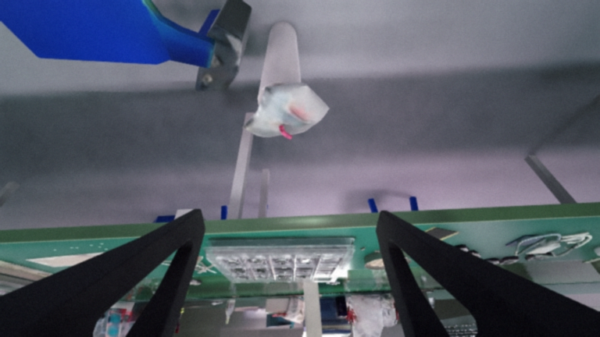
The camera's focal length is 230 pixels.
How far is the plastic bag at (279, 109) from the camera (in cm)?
60.1
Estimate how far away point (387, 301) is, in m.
1.00
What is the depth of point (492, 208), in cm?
44.2
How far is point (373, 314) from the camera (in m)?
1.01
